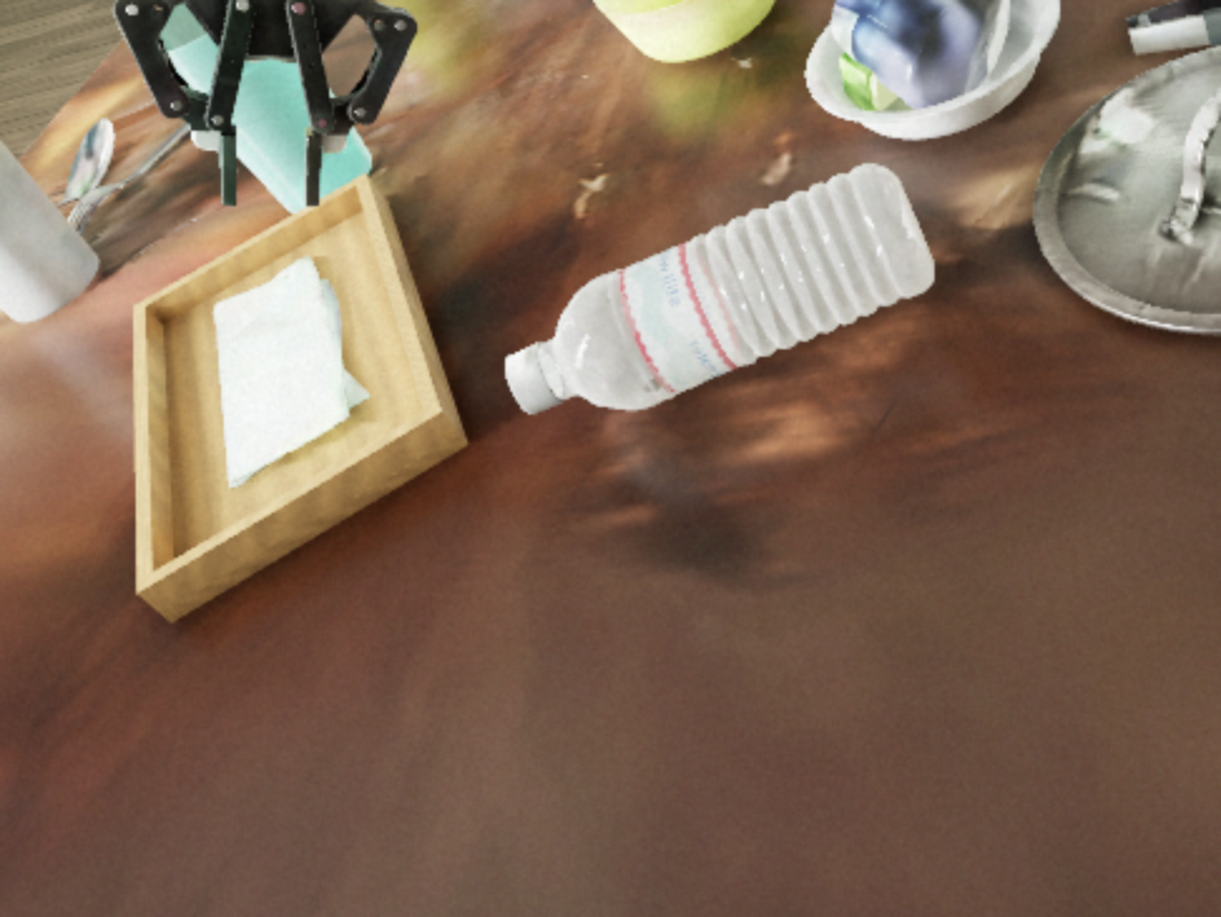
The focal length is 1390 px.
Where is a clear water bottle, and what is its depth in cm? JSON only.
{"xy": [707, 302], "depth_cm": 60.0}
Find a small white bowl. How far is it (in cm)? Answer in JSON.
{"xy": [1026, 41], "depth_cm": 73.5}
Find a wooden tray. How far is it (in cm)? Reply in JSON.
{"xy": [395, 453], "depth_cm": 65.9}
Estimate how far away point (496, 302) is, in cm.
75.2
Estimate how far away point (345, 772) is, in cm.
55.2
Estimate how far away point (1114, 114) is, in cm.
67.1
